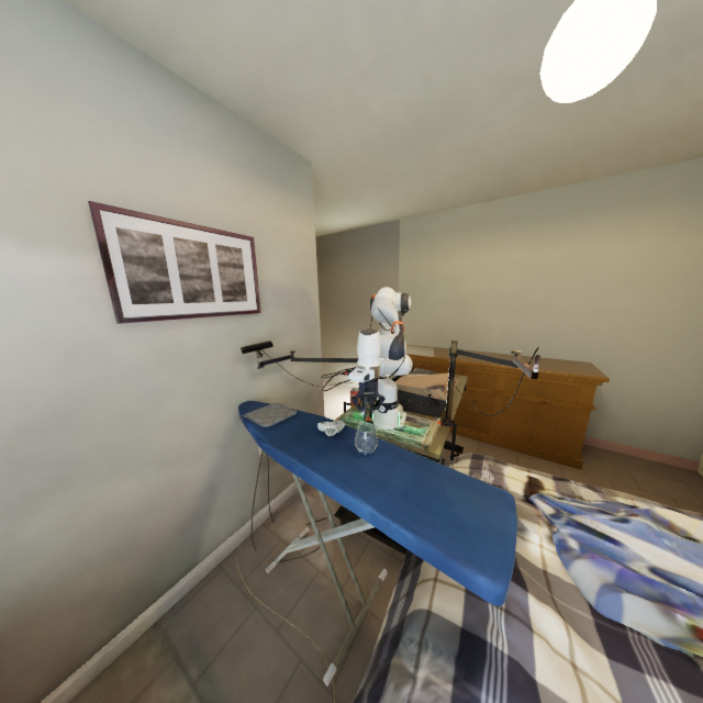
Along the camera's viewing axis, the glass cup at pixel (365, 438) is 91.2 cm out.
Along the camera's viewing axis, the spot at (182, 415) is 114.8 cm out.
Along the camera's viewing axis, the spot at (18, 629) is 80.0 cm out.
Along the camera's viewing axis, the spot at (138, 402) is 100.1 cm out.
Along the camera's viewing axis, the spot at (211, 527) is 133.3 cm out.
